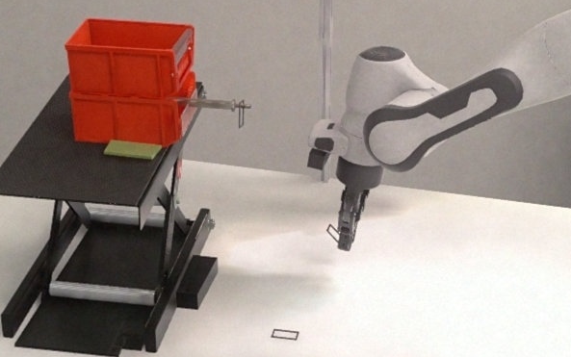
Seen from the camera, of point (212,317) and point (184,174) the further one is point (184,174).
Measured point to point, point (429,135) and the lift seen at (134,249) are 0.6 meters apart.
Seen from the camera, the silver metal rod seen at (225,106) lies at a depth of 2.1 meters.
